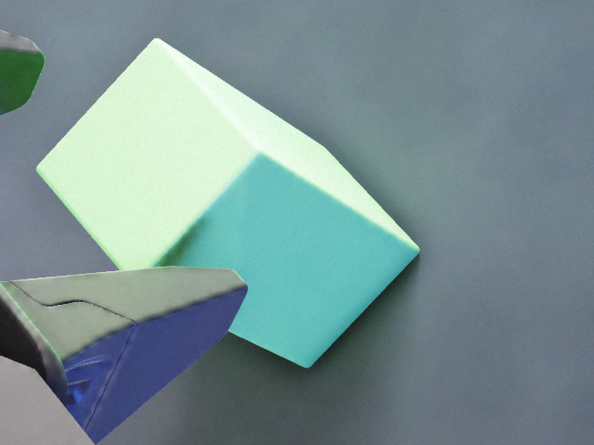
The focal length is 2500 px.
What depth would a depth sensor at the camera report for the green block at (165, 133)?
[A] 38cm [B] 20cm

A

What's the depth of the spot at (382, 94) in this frame?
[A] 23cm [B] 44cm

B

Compared with the spot at (317, 428), is the spot at (152, 297) closer to the camera?
[A] No [B] Yes

B

